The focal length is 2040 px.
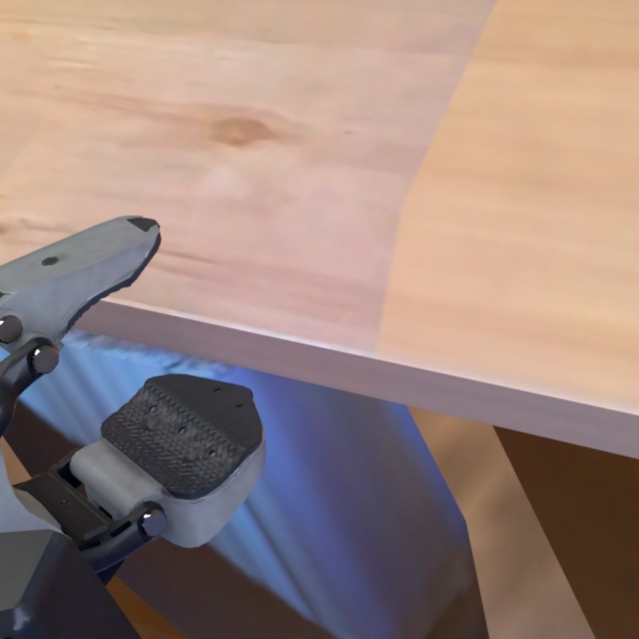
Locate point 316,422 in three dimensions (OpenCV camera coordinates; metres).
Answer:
(-0.001, 0.034, 0.684)

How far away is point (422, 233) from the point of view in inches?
24.84

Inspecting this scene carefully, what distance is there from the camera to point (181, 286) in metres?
0.66

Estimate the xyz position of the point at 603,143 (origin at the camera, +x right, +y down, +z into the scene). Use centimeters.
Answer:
(8.7, -5.4, 62.8)

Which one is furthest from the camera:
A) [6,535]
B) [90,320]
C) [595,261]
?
[90,320]

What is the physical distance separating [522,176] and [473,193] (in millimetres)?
16

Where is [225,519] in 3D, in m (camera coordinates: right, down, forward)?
(-0.026, 0.056, 0.570)

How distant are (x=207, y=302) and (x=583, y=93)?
0.451 ft

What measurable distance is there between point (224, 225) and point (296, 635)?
0.18 meters

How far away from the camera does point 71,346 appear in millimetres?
701

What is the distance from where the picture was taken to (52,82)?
2.647ft

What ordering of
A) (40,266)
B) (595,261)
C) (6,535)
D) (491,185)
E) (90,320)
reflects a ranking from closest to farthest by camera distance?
(6,535) < (40,266) < (595,261) < (491,185) < (90,320)

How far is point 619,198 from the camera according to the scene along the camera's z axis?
605mm

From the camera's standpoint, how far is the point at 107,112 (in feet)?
2.53

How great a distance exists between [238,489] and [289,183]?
0.15 meters

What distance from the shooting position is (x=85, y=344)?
69.9 centimetres

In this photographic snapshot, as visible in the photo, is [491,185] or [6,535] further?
[491,185]

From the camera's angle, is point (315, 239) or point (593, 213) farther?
point (315, 239)

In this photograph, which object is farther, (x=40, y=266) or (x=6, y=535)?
(x=40, y=266)

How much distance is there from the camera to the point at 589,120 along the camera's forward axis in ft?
2.10

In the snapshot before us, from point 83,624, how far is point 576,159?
0.824 ft

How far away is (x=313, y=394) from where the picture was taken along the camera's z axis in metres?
0.68

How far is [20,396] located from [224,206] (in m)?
0.13
